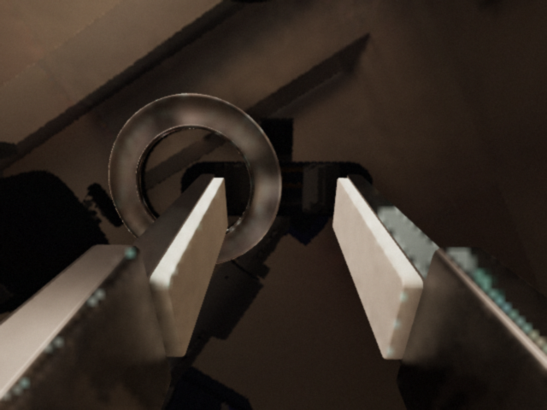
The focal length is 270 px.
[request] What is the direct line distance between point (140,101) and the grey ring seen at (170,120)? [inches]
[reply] 0.5
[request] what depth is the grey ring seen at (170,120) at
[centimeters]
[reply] 9.9
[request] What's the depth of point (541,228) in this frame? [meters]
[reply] 0.109
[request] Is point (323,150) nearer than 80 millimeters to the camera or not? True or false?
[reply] False
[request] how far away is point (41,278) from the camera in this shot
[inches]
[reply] 4.6
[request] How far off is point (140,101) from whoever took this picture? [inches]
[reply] 3.9
